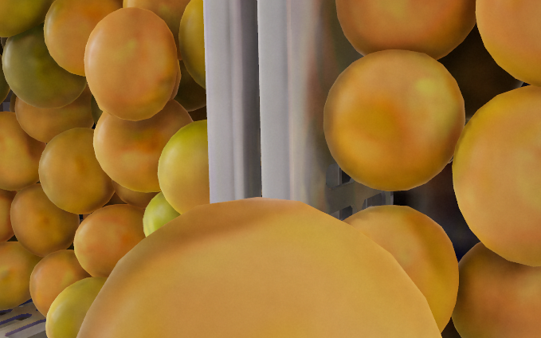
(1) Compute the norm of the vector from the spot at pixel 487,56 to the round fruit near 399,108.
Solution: About 6.2 centimeters
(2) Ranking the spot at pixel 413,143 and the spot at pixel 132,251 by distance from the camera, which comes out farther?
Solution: The spot at pixel 413,143
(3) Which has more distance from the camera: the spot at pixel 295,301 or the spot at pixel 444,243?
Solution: The spot at pixel 444,243
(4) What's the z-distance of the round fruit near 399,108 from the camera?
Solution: About 22.2 centimeters
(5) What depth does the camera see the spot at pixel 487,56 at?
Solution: About 25.5 centimeters
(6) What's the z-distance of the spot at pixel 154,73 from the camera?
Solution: About 30.3 centimeters
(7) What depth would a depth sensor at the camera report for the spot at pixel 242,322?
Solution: About 7.2 centimeters
